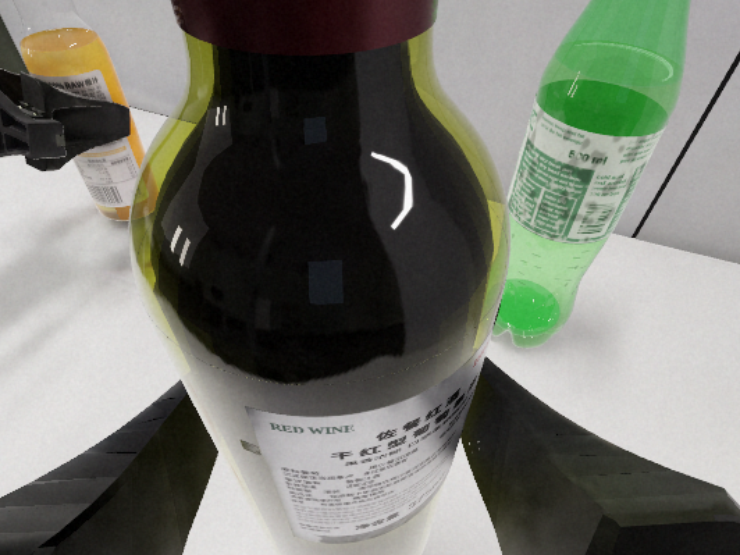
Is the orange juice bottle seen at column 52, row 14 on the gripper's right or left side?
I'd say left.
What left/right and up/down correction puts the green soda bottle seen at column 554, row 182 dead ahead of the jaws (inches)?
You'd go 4.1 inches right and 1.2 inches up.
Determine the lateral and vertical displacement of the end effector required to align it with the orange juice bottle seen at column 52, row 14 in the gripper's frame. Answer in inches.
It's 7.0 inches left and 4.5 inches up.
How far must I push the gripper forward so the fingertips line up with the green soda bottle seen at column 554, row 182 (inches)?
About 4.6 inches.
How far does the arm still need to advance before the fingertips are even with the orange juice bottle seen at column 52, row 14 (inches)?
About 9.9 inches along the axis.
